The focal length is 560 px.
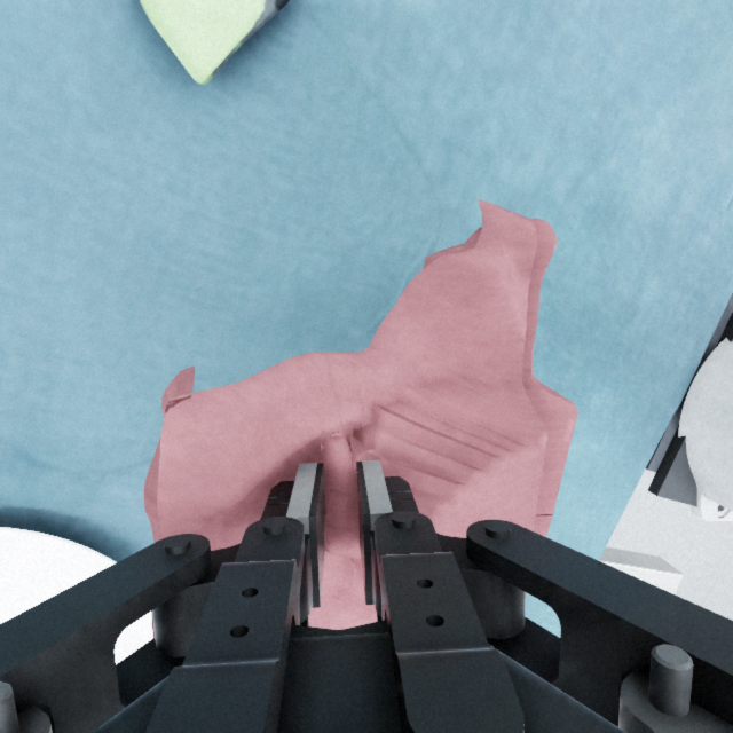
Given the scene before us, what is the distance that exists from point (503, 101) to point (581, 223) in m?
0.087

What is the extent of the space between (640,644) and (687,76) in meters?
0.361

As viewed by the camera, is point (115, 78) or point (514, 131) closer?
point (115, 78)

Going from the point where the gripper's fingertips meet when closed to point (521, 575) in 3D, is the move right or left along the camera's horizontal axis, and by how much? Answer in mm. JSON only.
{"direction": "right", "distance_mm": 34}

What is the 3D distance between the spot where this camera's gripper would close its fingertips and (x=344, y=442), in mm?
17

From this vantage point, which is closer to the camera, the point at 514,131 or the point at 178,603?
the point at 178,603

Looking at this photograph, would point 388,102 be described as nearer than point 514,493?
No

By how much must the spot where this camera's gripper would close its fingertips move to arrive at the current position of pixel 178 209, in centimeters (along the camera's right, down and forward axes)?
(-8.1, -11.2, 10.6)

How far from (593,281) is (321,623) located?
0.263m

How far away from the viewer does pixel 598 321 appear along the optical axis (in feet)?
1.172

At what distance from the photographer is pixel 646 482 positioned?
1492 mm

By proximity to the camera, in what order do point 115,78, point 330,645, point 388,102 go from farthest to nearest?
point 388,102, point 115,78, point 330,645

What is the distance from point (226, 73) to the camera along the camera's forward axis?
0.823 ft

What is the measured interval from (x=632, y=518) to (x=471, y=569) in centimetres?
161.6

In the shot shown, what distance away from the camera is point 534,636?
10.9cm

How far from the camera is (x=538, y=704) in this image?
68mm

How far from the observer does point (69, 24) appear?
0.228 m

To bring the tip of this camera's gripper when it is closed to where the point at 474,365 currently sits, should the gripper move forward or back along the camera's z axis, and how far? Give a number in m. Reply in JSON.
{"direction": "forward", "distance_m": 0.025}

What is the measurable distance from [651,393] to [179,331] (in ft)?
1.037

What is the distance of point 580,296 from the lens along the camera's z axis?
34.7cm

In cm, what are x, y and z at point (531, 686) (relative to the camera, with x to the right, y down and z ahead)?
(2.1, 4.1, 7.2)

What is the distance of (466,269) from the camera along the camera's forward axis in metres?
0.160

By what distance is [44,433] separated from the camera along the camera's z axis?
0.266m

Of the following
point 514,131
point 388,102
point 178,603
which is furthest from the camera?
point 514,131

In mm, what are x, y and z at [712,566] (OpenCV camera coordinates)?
(1052, 607, 1685)

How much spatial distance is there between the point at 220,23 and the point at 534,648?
0.255m

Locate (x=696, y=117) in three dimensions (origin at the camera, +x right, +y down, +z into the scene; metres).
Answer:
(0.203, -0.153, 0.340)
